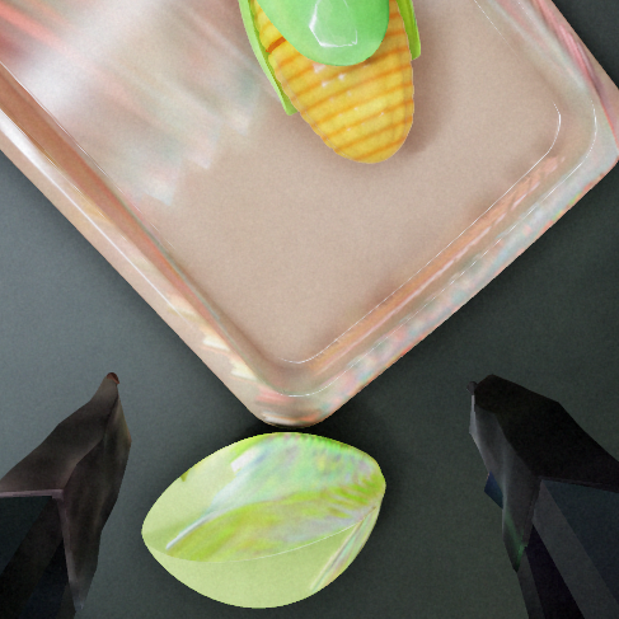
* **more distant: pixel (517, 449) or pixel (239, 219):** pixel (239, 219)
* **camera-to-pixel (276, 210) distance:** 22.2 cm
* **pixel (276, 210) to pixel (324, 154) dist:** 2.3 cm
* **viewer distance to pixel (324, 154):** 22.0 cm
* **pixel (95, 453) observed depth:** 10.4 cm
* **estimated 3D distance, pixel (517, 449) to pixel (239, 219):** 13.9 cm
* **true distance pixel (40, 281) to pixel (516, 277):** 15.2 cm
